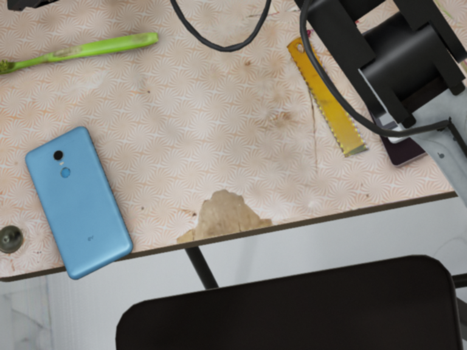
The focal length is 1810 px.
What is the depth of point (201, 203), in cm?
183.6
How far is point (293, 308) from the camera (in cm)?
204.6
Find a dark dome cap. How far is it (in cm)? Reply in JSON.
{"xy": [13, 239], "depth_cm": 188.2}
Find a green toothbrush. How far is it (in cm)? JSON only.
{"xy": [116, 43], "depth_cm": 190.2}
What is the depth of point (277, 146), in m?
1.83
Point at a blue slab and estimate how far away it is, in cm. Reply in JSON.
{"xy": [86, 211], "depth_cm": 186.1}
